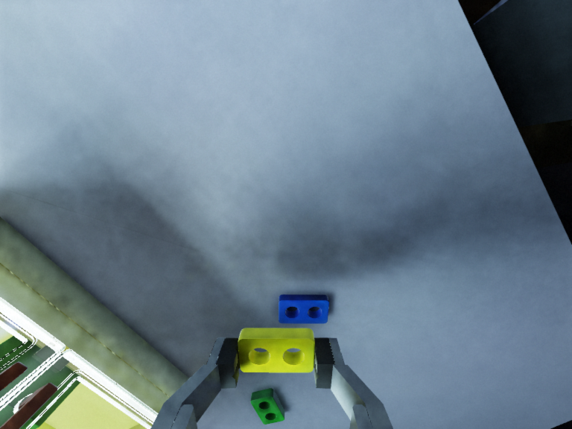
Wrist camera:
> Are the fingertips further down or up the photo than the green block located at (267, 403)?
Up.
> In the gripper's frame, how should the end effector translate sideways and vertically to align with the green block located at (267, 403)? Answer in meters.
0.015 m to the left, 0.147 m down.
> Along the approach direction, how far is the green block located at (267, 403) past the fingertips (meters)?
0.050 m.
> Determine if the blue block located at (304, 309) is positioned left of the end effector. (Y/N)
N.
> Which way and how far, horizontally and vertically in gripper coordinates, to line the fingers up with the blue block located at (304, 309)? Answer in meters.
0.022 m to the right, 0.013 m down.
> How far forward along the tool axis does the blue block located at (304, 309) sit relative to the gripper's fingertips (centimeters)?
4.2 cm.
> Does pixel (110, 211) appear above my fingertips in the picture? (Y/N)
Y.
